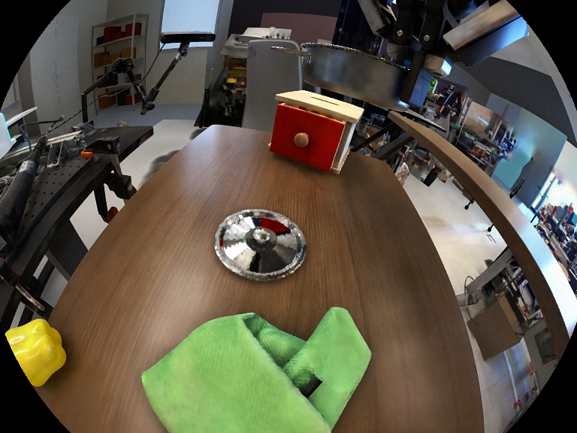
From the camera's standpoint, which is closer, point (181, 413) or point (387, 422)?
point (181, 413)

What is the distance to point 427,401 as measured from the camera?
0.11 meters

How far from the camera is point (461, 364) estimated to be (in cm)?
13.4

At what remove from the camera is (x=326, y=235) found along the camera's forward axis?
24.9cm

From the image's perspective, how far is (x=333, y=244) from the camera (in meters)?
0.24

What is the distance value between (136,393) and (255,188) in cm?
27.5

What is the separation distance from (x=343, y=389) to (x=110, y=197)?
1705 mm

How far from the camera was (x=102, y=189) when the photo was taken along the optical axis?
1.043 feet

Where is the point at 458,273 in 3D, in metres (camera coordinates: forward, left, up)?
(1.212, -1.301, -0.434)

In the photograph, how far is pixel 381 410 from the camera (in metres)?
0.11

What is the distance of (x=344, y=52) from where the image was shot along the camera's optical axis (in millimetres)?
98

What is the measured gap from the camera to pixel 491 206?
139 millimetres

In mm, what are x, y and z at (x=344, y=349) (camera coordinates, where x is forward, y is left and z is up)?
(122, -38, -91)

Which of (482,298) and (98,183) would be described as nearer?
(98,183)

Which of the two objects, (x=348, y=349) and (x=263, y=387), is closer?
(x=263, y=387)

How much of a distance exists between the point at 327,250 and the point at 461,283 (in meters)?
1.59

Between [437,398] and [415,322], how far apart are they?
89 millimetres
